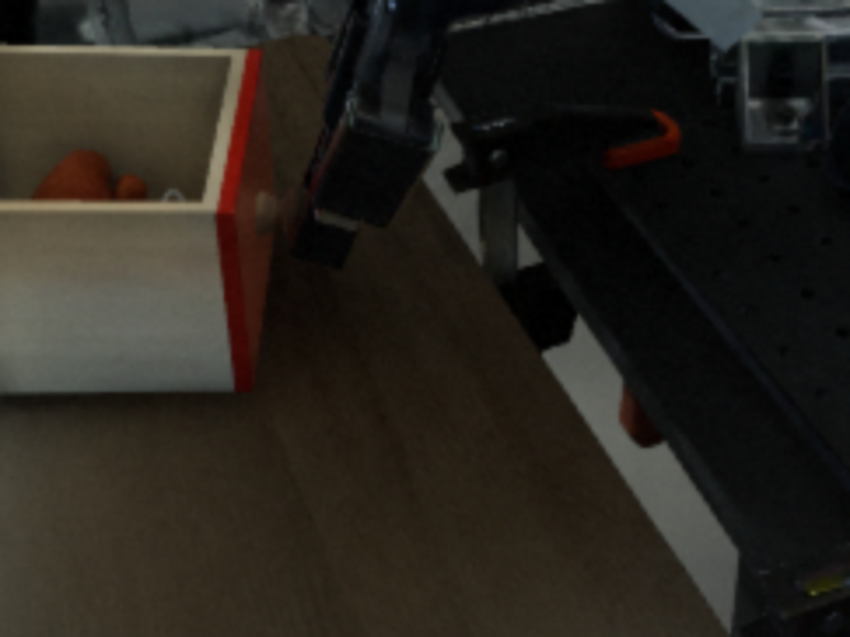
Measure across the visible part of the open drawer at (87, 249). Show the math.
Actual size: about 14.1 cm
Endpoints: (87, 46), (87, 391)
Size in the image = 391 - 46 = 345 px
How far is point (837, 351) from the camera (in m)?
0.497
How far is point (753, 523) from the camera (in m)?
0.445
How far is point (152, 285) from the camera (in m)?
0.473
